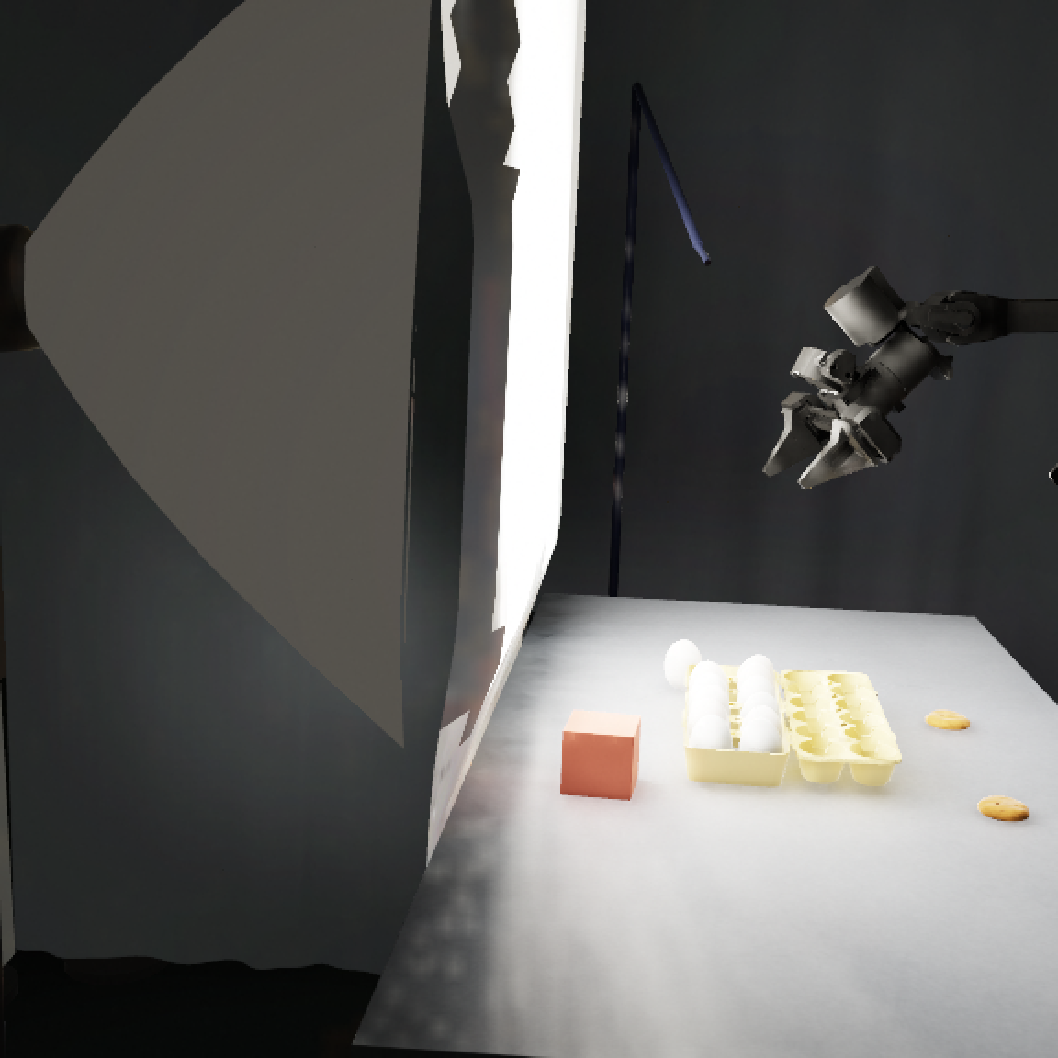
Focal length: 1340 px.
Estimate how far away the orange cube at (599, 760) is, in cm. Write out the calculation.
Physical size ~ 7.5 cm
Edges: (598, 796), (602, 713)
Size in the image = sqrt((602 - 598)**2 + (796 - 713)**2) = 83 px
Depth = focal length * physical size / size in the image = 1340 * 7.5 / 83 = 121.1 cm
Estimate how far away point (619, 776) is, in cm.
112.6
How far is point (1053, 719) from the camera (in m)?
1.41
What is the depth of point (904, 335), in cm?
142.0
